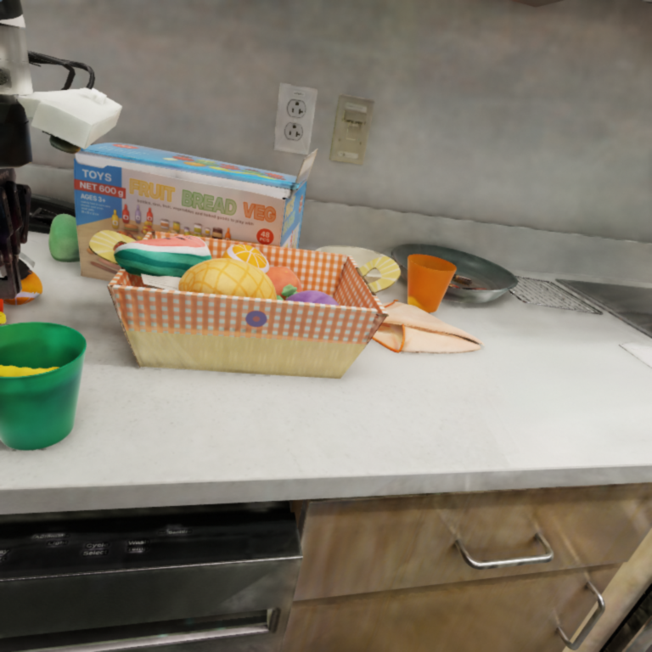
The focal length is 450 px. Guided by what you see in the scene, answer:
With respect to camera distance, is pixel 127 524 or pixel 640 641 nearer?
pixel 127 524

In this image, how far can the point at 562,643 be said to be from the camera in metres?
0.671

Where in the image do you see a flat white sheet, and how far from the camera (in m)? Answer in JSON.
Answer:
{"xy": [646, 357], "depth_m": 0.721}

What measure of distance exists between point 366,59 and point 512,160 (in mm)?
379

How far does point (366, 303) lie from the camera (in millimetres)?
508

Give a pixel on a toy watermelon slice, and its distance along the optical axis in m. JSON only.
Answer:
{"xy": [143, 259], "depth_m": 0.443}

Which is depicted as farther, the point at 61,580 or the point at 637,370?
the point at 637,370

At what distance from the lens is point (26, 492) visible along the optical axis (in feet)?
1.061

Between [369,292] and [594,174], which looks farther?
[594,174]

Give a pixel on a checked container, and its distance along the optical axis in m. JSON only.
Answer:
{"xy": [322, 345], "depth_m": 0.474}

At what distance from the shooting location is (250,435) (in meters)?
0.409

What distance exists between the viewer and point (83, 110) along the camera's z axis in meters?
0.359

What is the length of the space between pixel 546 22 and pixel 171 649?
1.117m

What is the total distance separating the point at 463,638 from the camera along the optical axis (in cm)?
59.8

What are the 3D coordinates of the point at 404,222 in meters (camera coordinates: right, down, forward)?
(0.169, -0.221, 0.961)

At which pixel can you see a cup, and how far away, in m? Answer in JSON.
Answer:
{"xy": [435, 280], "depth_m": 0.698}

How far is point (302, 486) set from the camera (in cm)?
37.8

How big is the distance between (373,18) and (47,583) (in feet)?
2.961

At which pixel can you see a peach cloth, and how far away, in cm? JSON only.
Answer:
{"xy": [406, 326], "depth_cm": 63.5}

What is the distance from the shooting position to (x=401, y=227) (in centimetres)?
96.5

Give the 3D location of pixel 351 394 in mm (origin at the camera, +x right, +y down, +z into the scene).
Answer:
(29, 75, 495)

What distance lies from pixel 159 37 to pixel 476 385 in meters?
0.734
